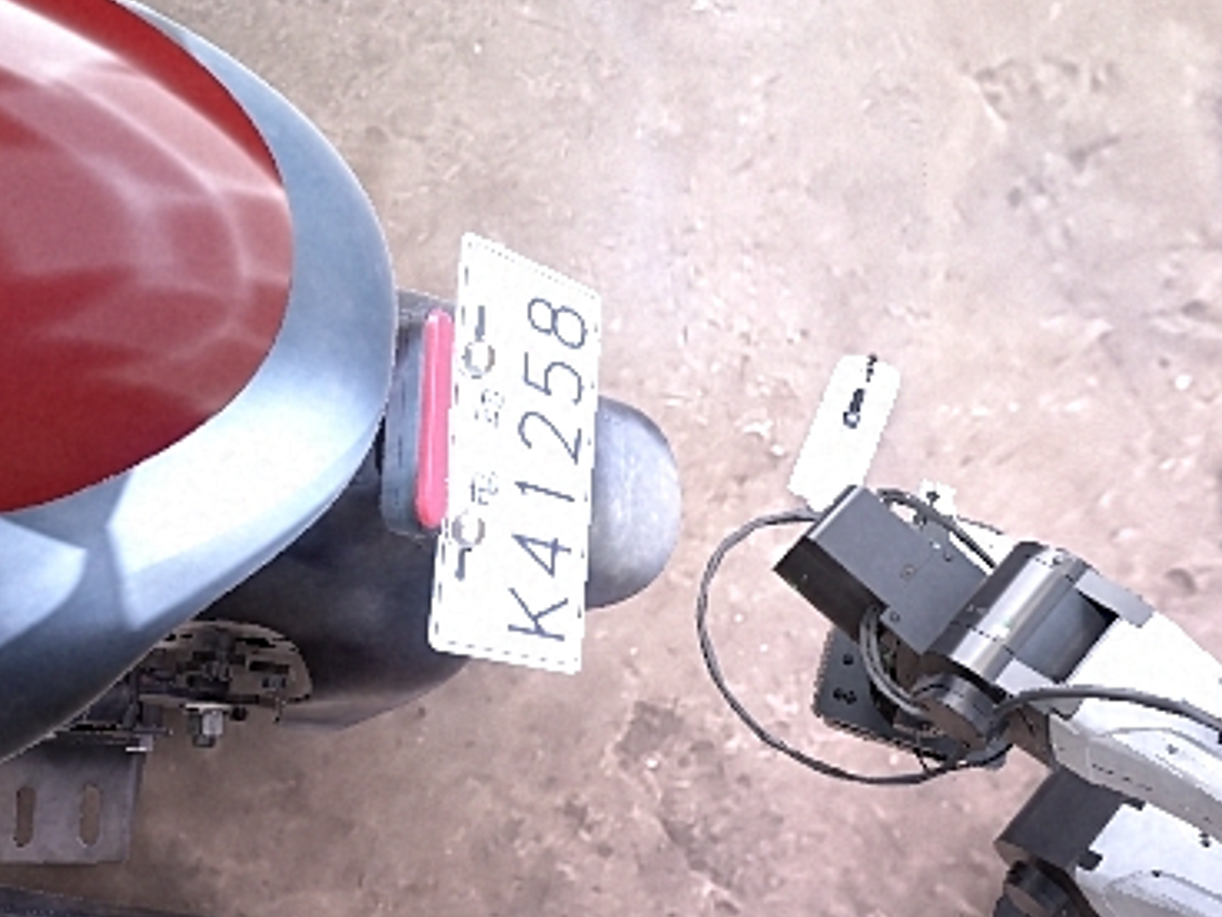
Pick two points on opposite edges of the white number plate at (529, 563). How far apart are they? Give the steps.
Physical size ≈ 17.9 cm
Edge pixels: (503, 661), (536, 263)
Apparent size = sqrt((536 - 503)^2 + (661 - 263)^2) = 399 px
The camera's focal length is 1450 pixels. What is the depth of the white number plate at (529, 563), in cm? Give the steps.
Depth = focal length * physical size / apparent size = 1450 * 17.9 / 399 = 65.1 cm
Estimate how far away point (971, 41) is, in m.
1.11
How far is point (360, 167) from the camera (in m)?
1.13
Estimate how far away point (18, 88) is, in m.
0.37
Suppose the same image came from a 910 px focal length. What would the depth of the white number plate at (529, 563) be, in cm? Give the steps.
Depth = focal length * physical size / apparent size = 910 * 17.9 / 399 = 40.8 cm
